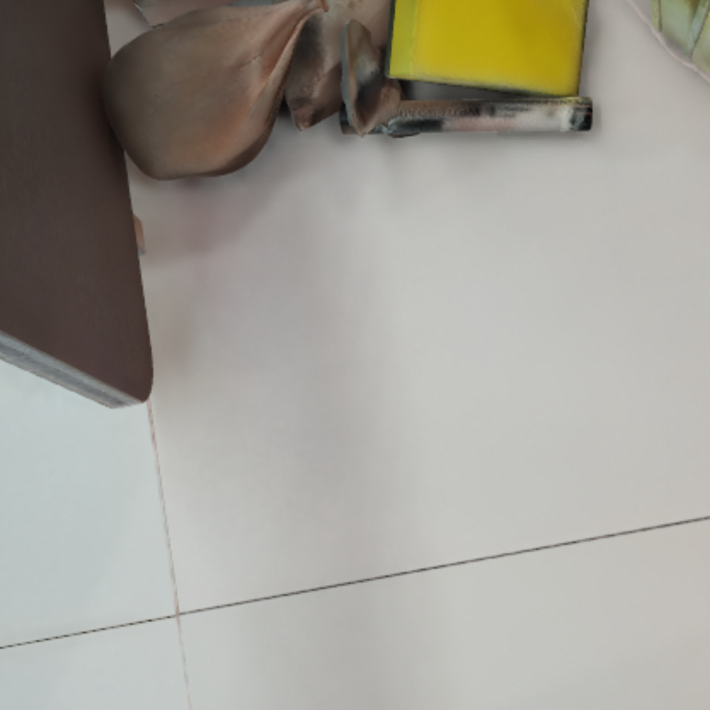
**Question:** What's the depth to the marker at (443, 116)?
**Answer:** Roughly 60.7 cm from the viewpoint.

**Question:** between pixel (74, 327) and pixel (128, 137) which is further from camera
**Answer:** It's pixel (128, 137).

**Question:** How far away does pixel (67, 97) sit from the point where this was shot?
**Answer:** 53.4 cm or so.

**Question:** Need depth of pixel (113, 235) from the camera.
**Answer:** I'd say 56.6 cm.

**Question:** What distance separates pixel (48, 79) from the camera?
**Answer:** About 51.1 cm.

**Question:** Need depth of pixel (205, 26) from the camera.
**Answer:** That's 55.9 cm.

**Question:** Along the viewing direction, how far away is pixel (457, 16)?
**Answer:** Roughly 56.4 cm.

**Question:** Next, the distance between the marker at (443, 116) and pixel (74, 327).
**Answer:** 23.5 cm or so.

